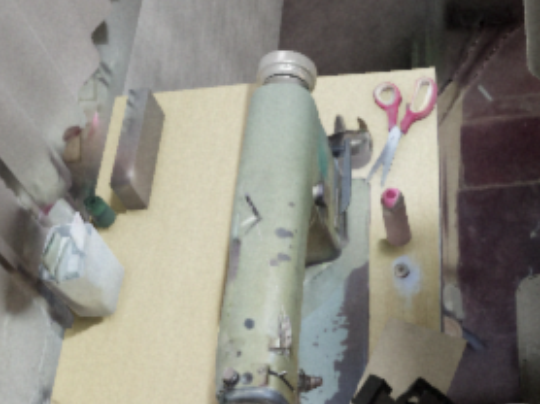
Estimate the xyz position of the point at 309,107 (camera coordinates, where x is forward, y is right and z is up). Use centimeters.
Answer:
(129.8, 5.4, 12.6)

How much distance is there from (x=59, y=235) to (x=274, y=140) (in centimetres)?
34.8

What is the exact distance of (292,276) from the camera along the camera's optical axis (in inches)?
45.18

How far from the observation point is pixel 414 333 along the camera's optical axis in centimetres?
128.5

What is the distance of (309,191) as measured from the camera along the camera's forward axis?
49.12 inches

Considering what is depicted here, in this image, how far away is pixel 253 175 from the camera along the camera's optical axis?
1.224 m

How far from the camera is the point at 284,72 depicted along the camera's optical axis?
1.326 metres

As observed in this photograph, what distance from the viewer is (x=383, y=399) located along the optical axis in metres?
1.088

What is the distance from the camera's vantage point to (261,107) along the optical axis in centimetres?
128.6

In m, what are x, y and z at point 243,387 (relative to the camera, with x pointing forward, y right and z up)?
(1.052, -0.029, -0.204)

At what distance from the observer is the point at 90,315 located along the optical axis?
1.436 m
